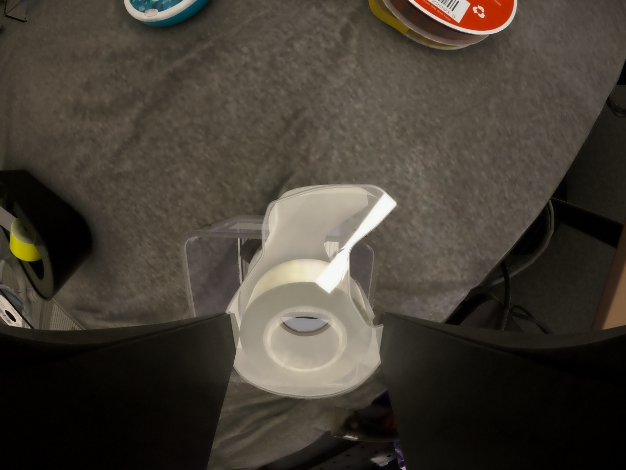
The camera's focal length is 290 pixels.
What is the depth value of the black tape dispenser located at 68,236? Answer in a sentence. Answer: The black tape dispenser located at 68,236 appears at a camera distance of 18.2 cm.
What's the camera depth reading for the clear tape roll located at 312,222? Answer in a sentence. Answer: Measured from the camera, the clear tape roll located at 312,222 is 7.8 cm away.
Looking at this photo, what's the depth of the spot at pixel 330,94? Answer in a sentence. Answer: In this image, the depth of the spot at pixel 330,94 is roughly 18.0 cm.
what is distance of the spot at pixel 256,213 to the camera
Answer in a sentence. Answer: The distance between the lens and the spot at pixel 256,213 is 20.8 cm.
